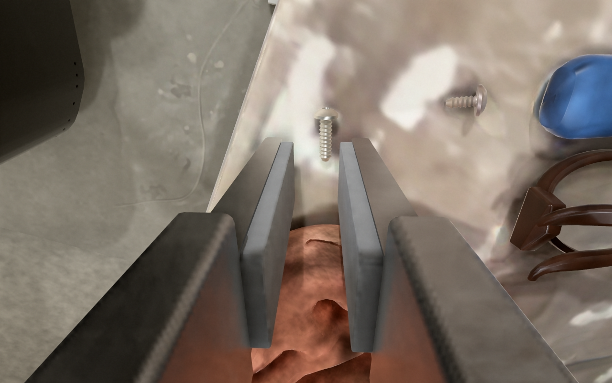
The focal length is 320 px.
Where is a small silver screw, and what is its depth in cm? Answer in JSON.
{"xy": [327, 114], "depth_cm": 8.5}
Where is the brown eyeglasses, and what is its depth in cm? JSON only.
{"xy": [578, 212], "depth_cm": 8.7}
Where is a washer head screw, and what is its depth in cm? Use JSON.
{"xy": [481, 99], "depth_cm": 8.5}
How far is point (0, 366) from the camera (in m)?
1.188
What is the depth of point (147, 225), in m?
1.010
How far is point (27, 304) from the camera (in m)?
1.083
